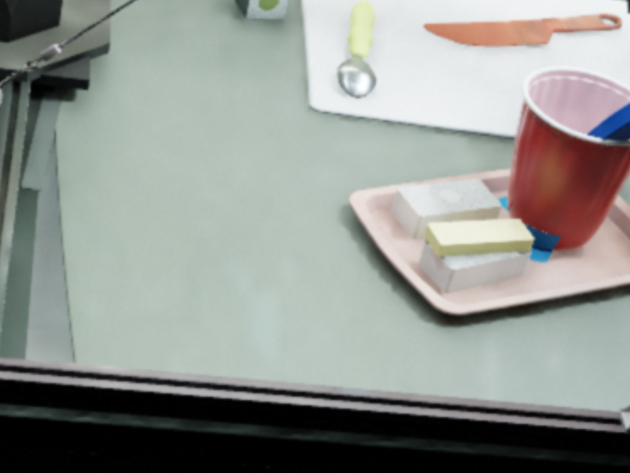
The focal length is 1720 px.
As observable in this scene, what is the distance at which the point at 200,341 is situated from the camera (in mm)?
1097

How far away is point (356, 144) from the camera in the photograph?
1.326 metres

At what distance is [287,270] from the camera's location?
1.176m

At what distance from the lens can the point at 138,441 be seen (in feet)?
3.385

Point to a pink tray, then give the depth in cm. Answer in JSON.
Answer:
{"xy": [629, 239], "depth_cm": 128.6}

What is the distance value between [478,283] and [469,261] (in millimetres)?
22

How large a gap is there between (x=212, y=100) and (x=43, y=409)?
1.267 ft

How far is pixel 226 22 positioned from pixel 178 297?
0.382 meters

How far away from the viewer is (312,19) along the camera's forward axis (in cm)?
146.3

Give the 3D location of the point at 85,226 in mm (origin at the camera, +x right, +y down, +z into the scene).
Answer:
(-155, -7, 1173)

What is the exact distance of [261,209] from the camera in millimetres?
1230

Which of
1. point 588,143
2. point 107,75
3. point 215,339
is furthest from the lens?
point 107,75

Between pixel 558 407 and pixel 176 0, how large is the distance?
55.4 centimetres

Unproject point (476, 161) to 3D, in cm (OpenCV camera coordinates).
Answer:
(12.6, -5.8, 134.0)

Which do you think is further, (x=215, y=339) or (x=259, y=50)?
(x=259, y=50)

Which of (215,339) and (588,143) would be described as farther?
(588,143)

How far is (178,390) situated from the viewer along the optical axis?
1.026 m

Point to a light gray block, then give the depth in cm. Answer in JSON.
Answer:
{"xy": [449, 275], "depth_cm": 117.6}

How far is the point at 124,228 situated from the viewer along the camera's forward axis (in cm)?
118.0
